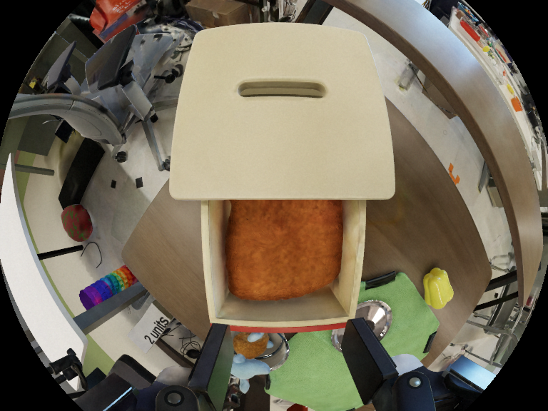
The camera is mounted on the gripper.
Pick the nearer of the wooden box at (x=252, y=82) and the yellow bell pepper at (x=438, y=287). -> wooden box
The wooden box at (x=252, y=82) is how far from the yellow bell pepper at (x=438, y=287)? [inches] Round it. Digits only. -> 13
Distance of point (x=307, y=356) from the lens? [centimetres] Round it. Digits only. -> 22
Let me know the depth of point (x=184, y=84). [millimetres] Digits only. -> 110
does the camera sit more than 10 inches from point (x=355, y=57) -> no
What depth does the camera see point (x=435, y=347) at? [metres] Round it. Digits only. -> 0.22
